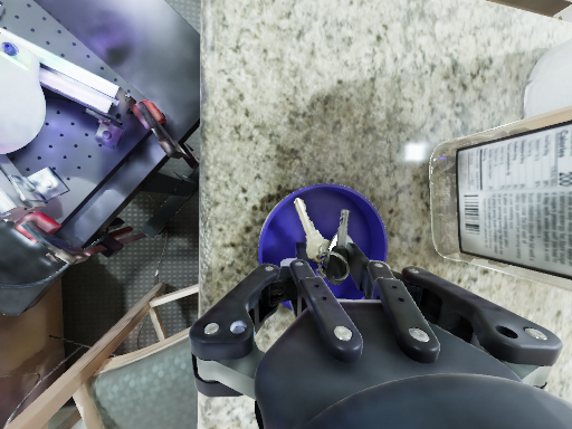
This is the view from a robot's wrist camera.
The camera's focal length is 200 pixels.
Input: Which is nearer to the fingertips of the gripper, pixel 477,277 or pixel 3,93?
Output: Go with pixel 477,277.
Input: Distance between end-effector fingertips and pixel 341,20?
Output: About 8.3 inches.
